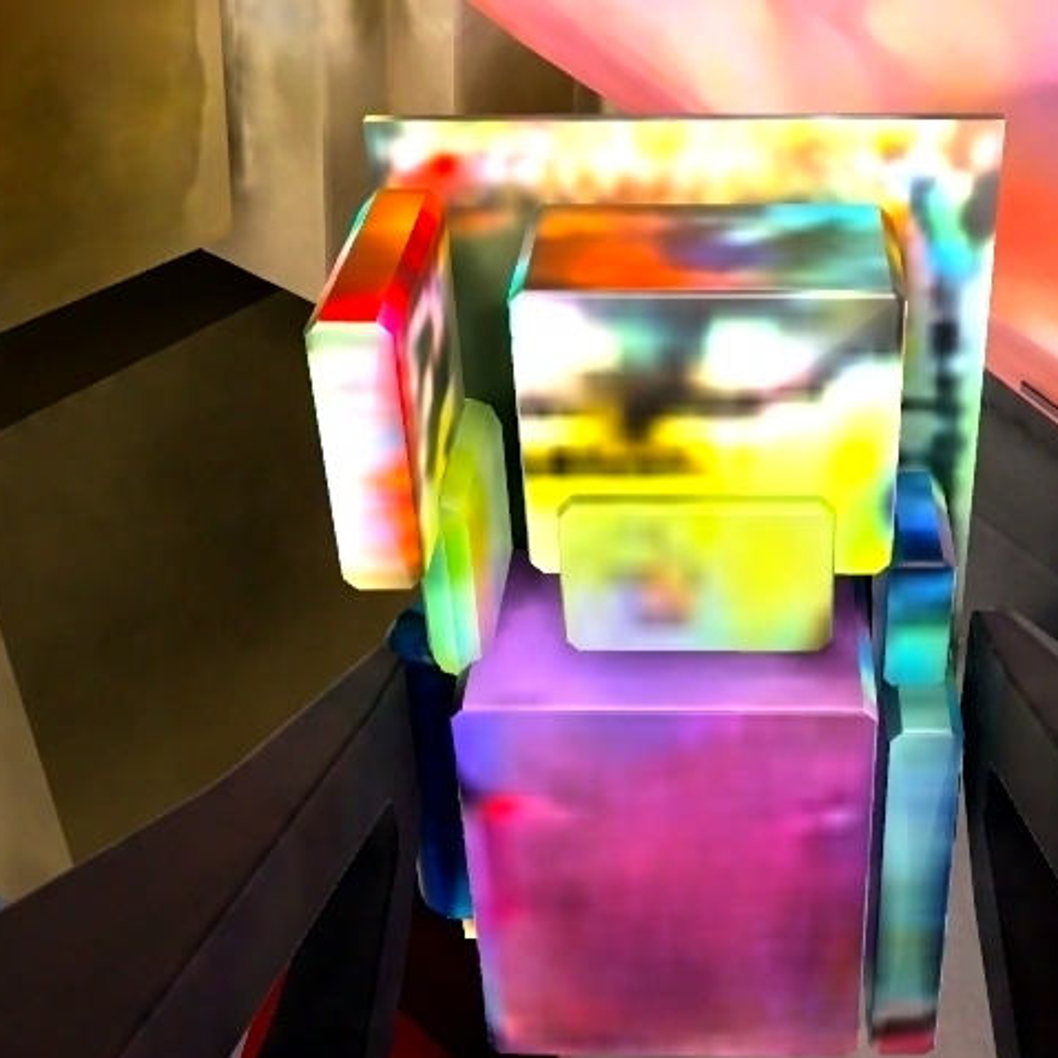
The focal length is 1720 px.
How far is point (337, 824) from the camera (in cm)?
12.4
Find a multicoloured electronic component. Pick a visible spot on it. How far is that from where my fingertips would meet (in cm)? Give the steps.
Where the fingertips would meet: at (691, 681), depth: about 15.5 cm
Multicoloured electronic component: at (733, 445), depth: about 13.0 cm
Ahead = object depth - fingertip depth = 13.0 - 15.5 = -2.5 cm
Right of the fingertips: about 0.4 cm
Down from the fingertips: about -2.0 cm
Total distance = sqrt(ahead^2 + right^2 + down^2) = sqrt((-2.5)^2 + 0.4^2 + (-2.0)^2) = 3.2 cm
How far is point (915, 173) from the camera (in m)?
0.134
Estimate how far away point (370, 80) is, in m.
1.036
